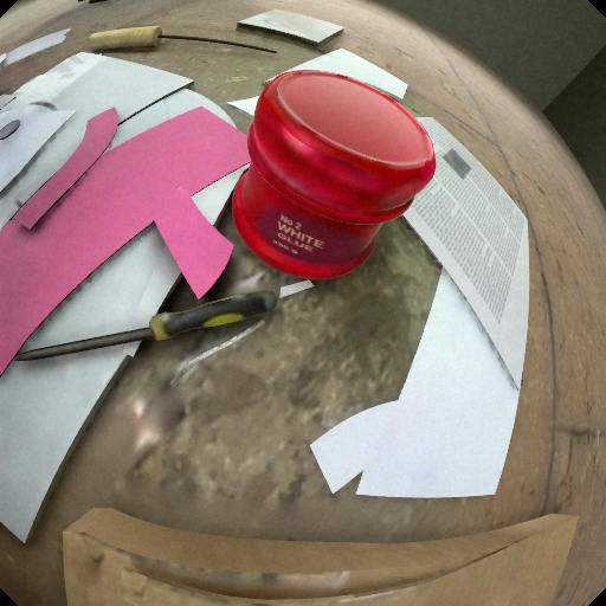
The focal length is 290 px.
The nearer to the camera, of the spot at (453, 450) and the red plastic container located at (303, 227), is the red plastic container located at (303, 227).
Measured from the camera, the farther of the spot at (211, 413) and the white paper located at (437, 455) is the white paper located at (437, 455).
By my estimate, the screwdriver located at (240, 310) is 125 millimetres from the camera.
Measured in 3D, the distance from the white paper located at (437, 455) to the red plastic container located at (303, 227) is 147 millimetres.
